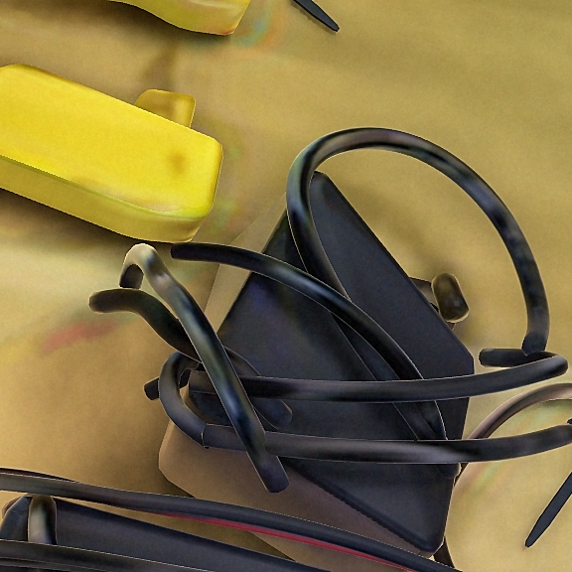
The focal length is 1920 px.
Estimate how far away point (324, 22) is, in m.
0.446
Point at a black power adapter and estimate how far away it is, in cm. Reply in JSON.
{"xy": [311, 289], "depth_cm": 35.9}
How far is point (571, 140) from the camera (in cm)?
45.6
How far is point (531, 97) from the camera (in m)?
0.457
